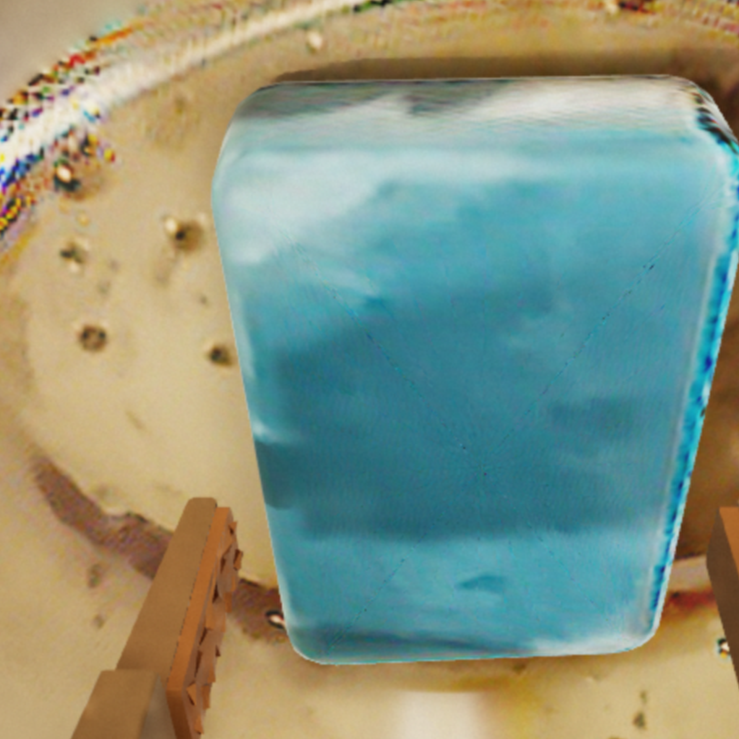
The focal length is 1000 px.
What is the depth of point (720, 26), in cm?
14.3
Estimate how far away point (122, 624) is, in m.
0.206
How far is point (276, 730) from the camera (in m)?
0.222
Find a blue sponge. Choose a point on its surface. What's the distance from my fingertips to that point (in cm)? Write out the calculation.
Where the fingertips would meet: pixel (476, 533), depth ≈ 15.4 cm
Blue sponge: pixel (373, 273), depth ≈ 13.6 cm
Forward = object depth - fingertip depth = 13.6 - 15.4 = -1.8 cm
Right of the fingertips ≈ -1.4 cm
Down from the fingertips ≈ -3.7 cm
Total distance = sqrt(forward^2 + right^2 + down^2) = sqrt((-1.8)^2 + (-1.4)^2 + (-3.7)^2) = 4.3 cm
